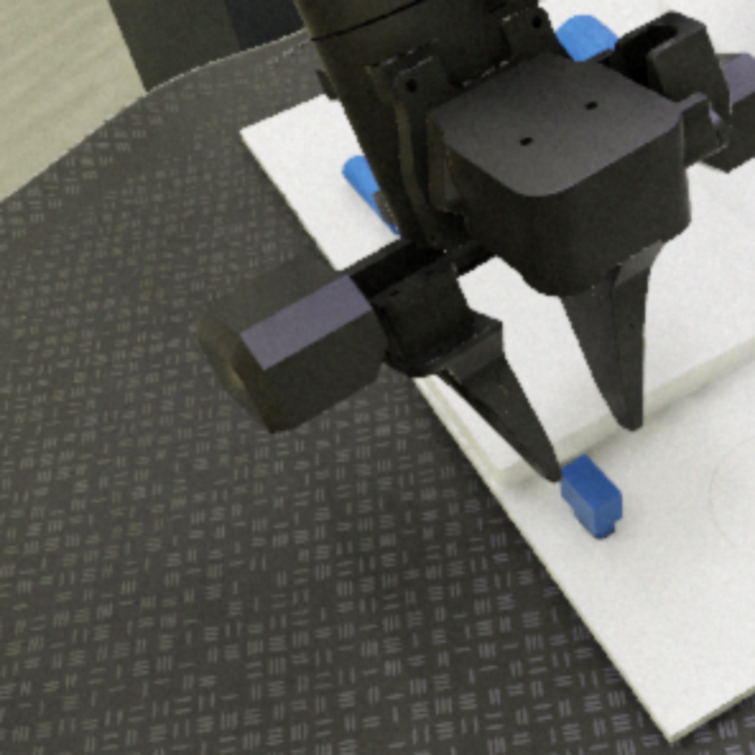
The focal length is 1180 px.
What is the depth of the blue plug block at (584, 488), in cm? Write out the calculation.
Real span ≈ 2.6 cm
Edge pixels: (566, 467), (614, 523)
Span in the image = √((614 - 566)² + (523 - 467)²) = 74 px
Distance = focal length · real span / span in the image = 1180 · 2.6 / 74 = 41.5 cm
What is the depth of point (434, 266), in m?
0.336
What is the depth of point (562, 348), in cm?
46.6
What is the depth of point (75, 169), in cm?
60.8
